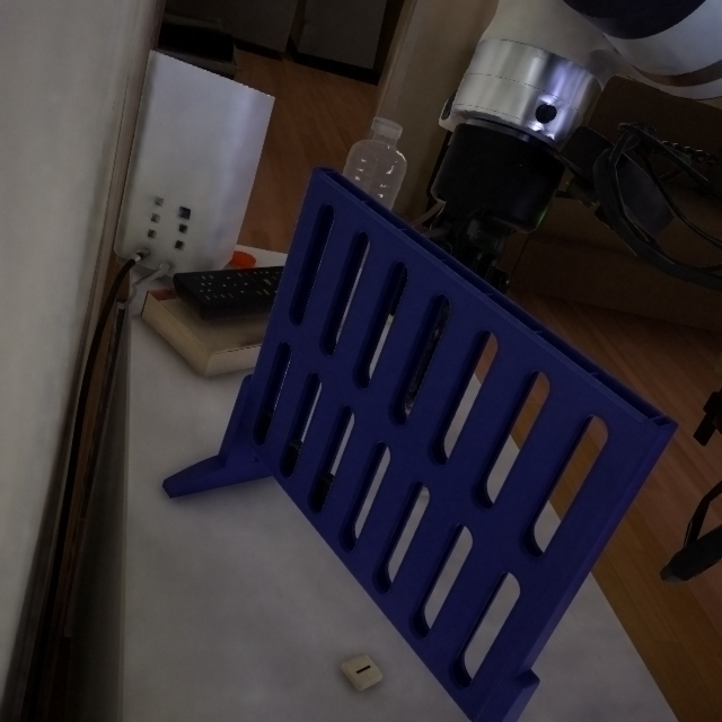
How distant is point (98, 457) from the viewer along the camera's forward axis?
1.024 metres

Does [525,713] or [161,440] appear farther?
[161,440]

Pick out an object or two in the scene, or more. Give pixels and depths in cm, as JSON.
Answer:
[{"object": "blue game board", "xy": [498, 536], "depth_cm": 40.6}, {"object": "single letter tile", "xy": [355, 672], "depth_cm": 49.1}, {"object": "white router", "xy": [218, 161], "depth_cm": 76.3}, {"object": "black remote", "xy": [257, 291], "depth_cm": 76.4}]

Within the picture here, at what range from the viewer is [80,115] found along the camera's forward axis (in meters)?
0.264

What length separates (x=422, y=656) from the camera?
456 mm

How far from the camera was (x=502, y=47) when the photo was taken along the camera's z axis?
51.7 centimetres

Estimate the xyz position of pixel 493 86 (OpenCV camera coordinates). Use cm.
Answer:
(8.2, -17.1, 51.7)

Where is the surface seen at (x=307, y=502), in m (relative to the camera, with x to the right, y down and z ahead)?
(-0.034, 0.089, 0.524)

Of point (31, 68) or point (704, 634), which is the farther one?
point (704, 634)

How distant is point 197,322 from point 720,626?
1378 millimetres

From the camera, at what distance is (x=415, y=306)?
434 mm

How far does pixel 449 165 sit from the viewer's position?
1.771 ft

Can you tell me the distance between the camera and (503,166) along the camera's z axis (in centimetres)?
51.9

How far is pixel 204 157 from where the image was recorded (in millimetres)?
763

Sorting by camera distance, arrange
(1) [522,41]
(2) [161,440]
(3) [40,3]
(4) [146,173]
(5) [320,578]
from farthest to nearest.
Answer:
(4) [146,173]
(2) [161,440]
(5) [320,578]
(1) [522,41]
(3) [40,3]

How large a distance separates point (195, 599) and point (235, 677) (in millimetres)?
59

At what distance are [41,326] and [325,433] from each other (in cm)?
26.6

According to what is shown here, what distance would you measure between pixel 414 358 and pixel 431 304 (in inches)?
1.62
